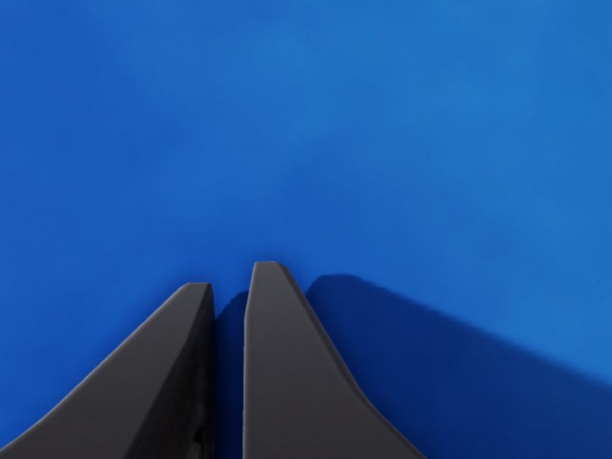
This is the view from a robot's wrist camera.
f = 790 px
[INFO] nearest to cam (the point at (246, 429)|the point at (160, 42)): point at (246, 429)
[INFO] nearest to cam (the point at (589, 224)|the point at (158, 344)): point at (158, 344)
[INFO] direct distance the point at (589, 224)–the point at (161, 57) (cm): 5.4
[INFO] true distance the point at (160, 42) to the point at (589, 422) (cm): 6.6
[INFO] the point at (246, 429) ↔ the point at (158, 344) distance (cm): 2.2
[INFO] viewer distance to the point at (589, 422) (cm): 8.8
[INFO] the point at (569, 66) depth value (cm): 9.5
